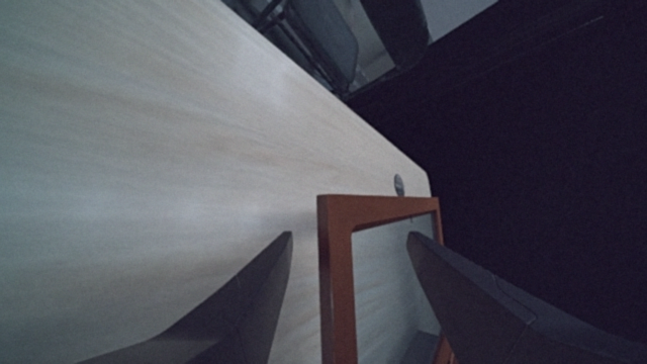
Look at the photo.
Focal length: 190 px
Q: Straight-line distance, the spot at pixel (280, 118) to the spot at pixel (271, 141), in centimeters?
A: roughly 2.5 centimeters
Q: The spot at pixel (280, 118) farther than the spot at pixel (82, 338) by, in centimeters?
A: roughly 9.4 centimeters
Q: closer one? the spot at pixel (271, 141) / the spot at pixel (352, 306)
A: the spot at pixel (352, 306)
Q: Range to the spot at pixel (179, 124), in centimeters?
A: roughly 10.5 centimeters
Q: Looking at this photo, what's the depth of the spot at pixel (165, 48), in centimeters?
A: roughly 10.7 centimeters
